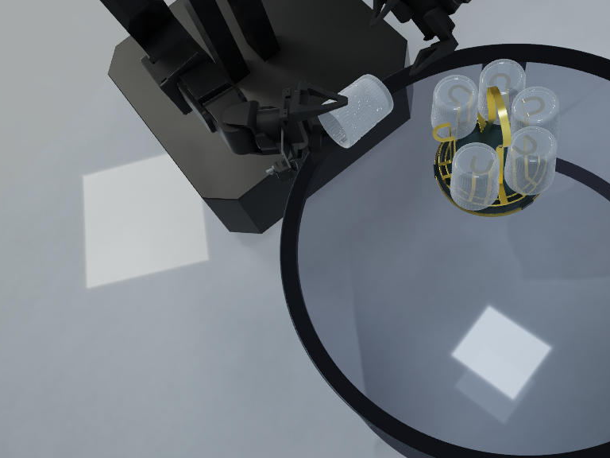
A string stretched from the gold cup rack at (491, 93) to the clear glass at (348, 127) would measure 0.26 m.
distance from the spot at (268, 192) to the spot at (159, 58) is roughly 0.46 m
The gold cup rack at (491, 93) sits 1.15 m from the camera.
